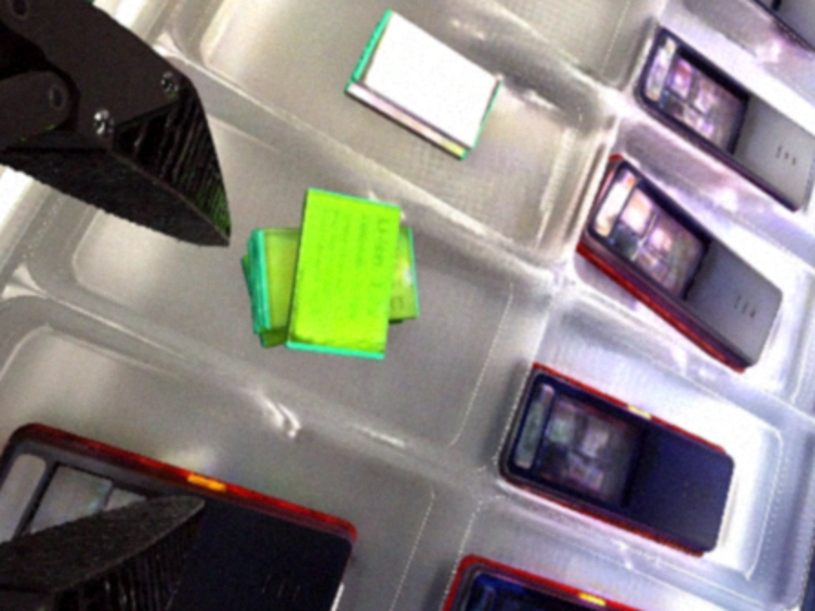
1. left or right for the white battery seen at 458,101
Right
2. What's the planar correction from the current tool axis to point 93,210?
6 cm left and 6 cm up
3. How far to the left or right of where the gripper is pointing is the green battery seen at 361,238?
3 cm right
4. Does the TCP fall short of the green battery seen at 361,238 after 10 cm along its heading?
No
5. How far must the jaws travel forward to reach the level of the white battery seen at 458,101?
8 cm
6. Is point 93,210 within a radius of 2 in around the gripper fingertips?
No
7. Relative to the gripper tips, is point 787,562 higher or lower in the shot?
Lower
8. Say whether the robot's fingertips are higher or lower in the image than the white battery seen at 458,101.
Lower
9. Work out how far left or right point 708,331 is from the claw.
17 cm right
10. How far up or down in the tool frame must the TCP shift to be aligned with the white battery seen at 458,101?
11 cm up
